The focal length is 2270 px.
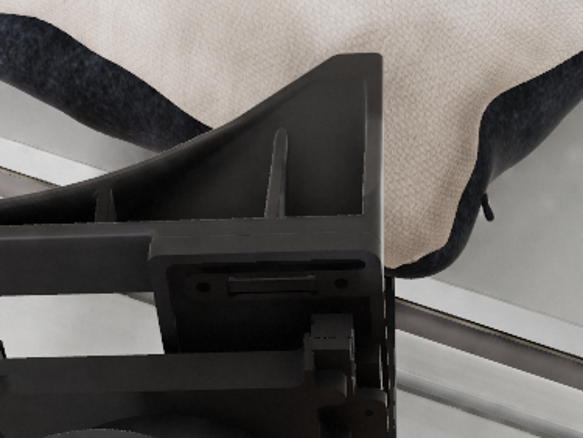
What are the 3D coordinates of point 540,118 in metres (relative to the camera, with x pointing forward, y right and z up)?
(0.595, 0.065, 0.026)

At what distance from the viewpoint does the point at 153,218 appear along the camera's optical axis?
20.41 inches

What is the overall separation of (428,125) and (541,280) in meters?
0.10

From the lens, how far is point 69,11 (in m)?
0.64

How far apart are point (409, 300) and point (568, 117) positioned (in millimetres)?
76

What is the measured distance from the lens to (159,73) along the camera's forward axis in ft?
2.02

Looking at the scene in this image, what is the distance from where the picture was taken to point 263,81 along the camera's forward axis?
0.60 meters

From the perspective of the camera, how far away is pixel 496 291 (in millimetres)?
673

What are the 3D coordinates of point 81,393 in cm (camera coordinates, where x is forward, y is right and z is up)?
(49.6, -4.6, -3.8)

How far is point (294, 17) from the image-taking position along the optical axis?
59.8 centimetres

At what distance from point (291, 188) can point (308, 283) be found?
0.04m

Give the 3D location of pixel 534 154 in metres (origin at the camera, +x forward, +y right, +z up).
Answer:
(0.698, 0.074, 0.020)

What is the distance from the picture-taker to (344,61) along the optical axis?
0.55 metres

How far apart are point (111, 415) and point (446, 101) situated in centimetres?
14.0

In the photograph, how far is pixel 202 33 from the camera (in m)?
0.61

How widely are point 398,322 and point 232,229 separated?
207 mm

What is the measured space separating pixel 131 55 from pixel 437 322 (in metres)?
0.14

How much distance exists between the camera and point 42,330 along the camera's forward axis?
68.6cm
